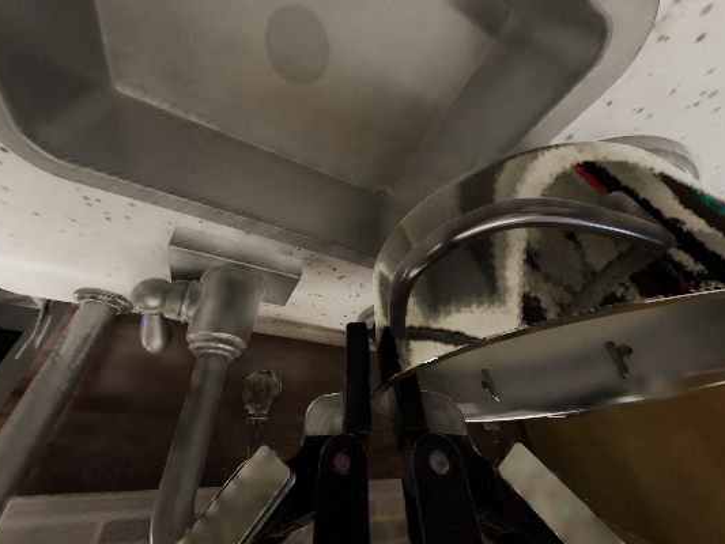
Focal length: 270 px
What distance separates the silver pot at (512, 312) from the camera, in cm? A rough figure will do. Spell it out.
Six centimetres.
Tell me how far into the scene the surface at (385, 294) sits, measured from the camera. Use cm. A rough figure will do. Spell it out.
Ten centimetres.
distance camera the tap lever at (151, 298)
Use cm. A rough figure will do. Spell it out.
Sixteen centimetres.
depth of the tap spout at (196, 438)
Use cm. A rough figure will do. Spell it out.
Fourteen centimetres.
If I'm looking through this camera, how far away is the surface at (343, 151), in cm? A rough figure will do. Spell it out.
Twenty-one centimetres.
